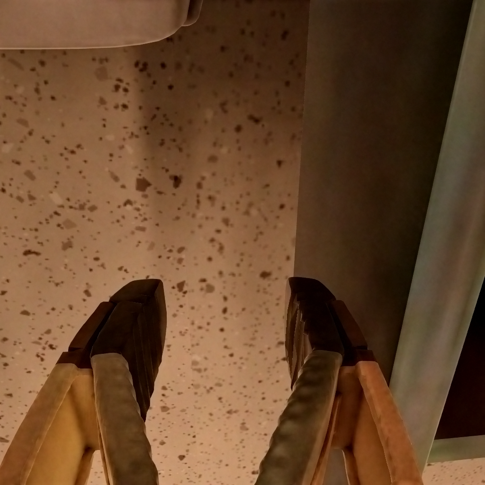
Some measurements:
> In the approach direction, what's the distance between the fingertips and point (338, 210)?
A) 2 cm
B) 6 cm
C) 4 cm
C)
> In the approach direction, what's the distance between the fingertips and point (316, 189)?
A) 3 cm
B) 2 cm
C) 7 cm
D) 5 cm
C)
> In the approach direction, what's the distance between the fingertips and point (379, 83)? I need it in cm. Roughly is fine.
1 cm
